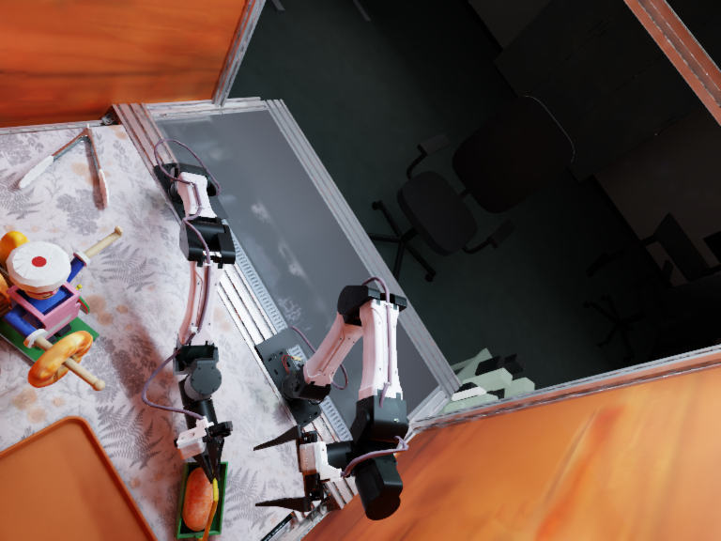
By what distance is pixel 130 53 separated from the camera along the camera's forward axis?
41.27 inches

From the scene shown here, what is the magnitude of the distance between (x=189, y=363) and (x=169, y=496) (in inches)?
10.85

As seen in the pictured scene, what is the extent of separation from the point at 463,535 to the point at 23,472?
77.7 cm

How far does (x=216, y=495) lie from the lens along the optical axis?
766 millimetres

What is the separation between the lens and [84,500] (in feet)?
2.521

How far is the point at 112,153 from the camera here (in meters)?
1.096

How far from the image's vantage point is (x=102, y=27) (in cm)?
95.0

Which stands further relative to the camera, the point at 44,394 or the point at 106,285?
the point at 106,285

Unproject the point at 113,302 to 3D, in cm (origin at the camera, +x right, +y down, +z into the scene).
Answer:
(-56.9, 7.4, 94.2)

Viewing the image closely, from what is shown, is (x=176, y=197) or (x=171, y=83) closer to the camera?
(x=176, y=197)

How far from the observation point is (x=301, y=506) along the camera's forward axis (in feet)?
2.040

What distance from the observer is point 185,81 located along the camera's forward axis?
1.237 m

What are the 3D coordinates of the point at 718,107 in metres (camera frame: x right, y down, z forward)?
(0.453, -0.206, 0.518)

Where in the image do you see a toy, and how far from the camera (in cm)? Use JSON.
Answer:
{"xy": [67, 310], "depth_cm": 72.8}

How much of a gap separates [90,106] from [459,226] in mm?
1773

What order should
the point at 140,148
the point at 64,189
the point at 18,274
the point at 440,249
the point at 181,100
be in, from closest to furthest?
the point at 18,274 → the point at 64,189 → the point at 140,148 → the point at 181,100 → the point at 440,249

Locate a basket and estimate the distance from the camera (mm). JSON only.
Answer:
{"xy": [215, 526], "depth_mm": 857}

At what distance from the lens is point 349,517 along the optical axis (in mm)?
941

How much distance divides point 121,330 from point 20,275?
36.5cm

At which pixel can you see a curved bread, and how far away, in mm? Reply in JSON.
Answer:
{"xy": [58, 354], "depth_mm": 640}
